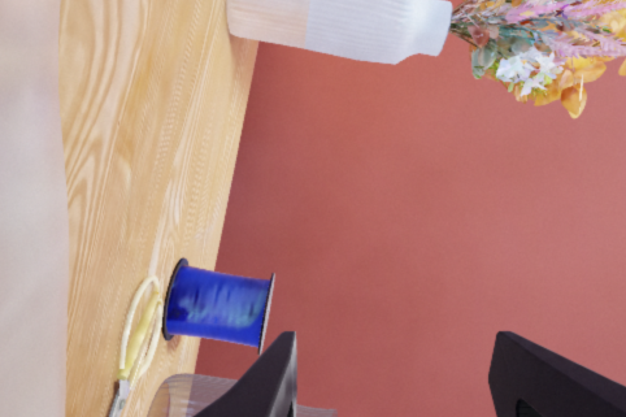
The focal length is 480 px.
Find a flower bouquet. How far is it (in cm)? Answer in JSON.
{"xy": [511, 50], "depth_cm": 51.7}
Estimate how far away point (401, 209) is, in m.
1.03
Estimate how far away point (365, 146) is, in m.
0.96
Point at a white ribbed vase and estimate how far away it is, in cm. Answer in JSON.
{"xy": [369, 7], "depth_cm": 50.3}
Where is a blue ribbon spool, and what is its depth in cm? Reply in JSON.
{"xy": [191, 298], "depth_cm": 47.6}
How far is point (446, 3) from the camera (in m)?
0.53
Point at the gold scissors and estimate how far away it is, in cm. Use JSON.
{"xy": [138, 341], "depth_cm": 38.3}
